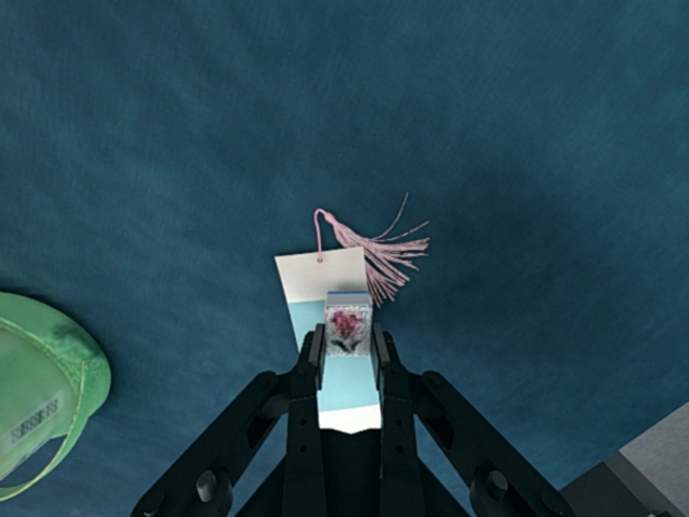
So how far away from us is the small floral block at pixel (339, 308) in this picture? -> Measured from the camera, the small floral block at pixel (339, 308) is 145 millimeters away.
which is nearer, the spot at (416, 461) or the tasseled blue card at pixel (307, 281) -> Between the spot at (416, 461) and the tasseled blue card at pixel (307, 281), the lens is nearest to the spot at (416, 461).
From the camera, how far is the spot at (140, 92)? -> Looking through the camera, the spot at (140, 92) is about 138 millimeters away.
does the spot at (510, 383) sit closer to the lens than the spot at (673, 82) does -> nope
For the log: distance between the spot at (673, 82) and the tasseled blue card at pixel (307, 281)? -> The spot at (673, 82) and the tasseled blue card at pixel (307, 281) sit about 271 millimeters from each other.
